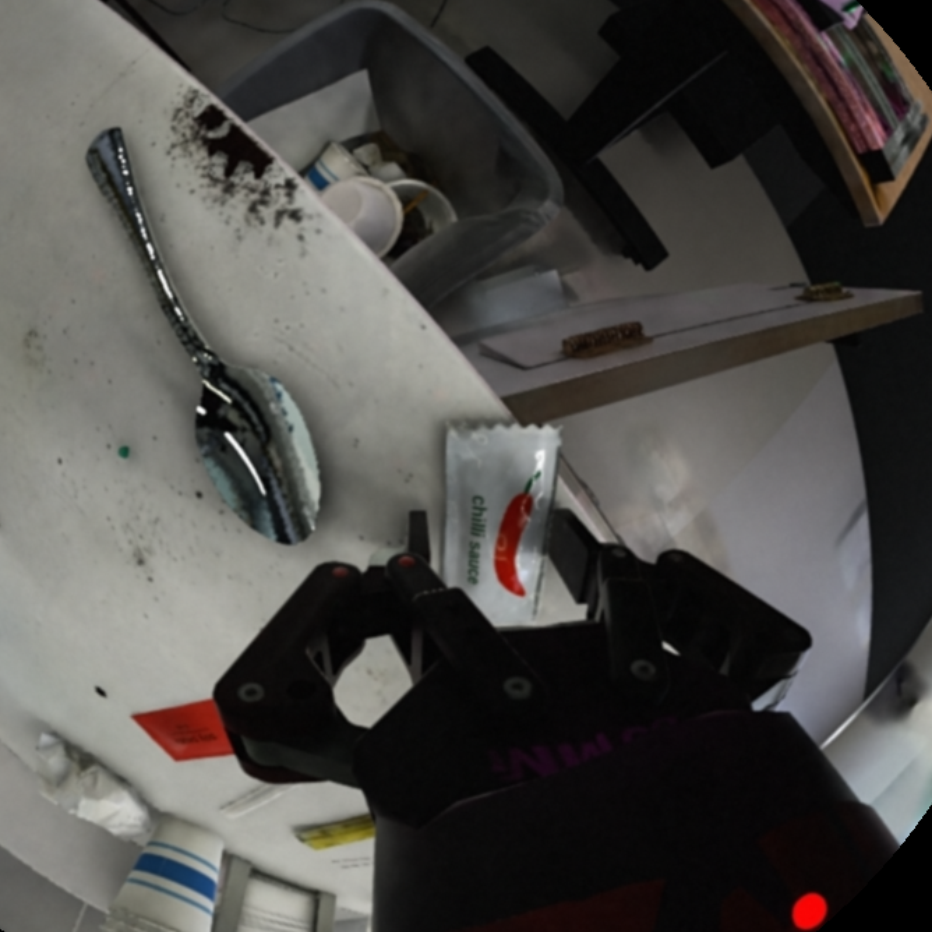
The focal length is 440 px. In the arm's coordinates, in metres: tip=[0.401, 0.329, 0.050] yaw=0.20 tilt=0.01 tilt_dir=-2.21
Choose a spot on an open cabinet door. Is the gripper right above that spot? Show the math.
Open cabinet door: pixel (692, 334)
Where the gripper would land: (479, 511)
Gap right in the image ≈ 0.141 m
Gap up in the image ≈ 0.086 m
Image right, in the arm's axes = (cos(yaw), sin(yaw)) = (cos(0.20), sin(0.20)) = (0.980, 0.199)
Image up, in the arm's axes = (-sin(yaw), cos(yaw)) = (-0.199, 0.980)
Move = gap right · image right + gap up · image up = 0.141 · (0.980, 0.199) + 0.086 · (-0.199, 0.980) = (0.121, 0.112) m
Goal = tip + move = (0.401, 0.329) + (0.121, 0.112) = (0.522, 0.441) m
Distance to move = √(0.121² + 0.112²) = 0.165 m
Lined up (within 0.02 m)? 0.165 ≥ 0.02, so no
